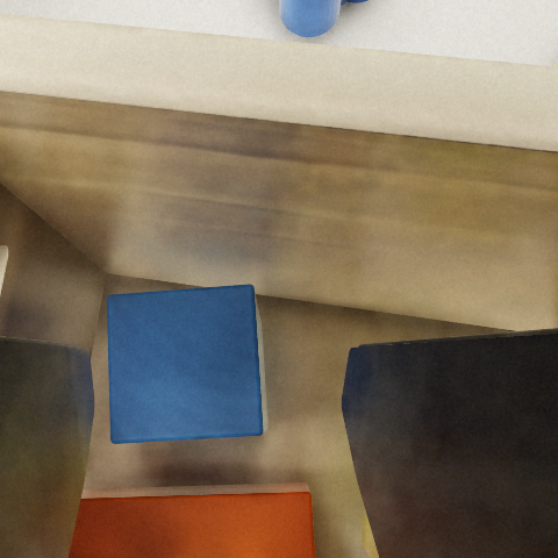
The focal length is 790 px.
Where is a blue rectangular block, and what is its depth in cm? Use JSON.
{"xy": [172, 355], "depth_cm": 15.2}
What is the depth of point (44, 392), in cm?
8.1
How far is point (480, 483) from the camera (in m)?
0.065
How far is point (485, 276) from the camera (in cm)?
14.8
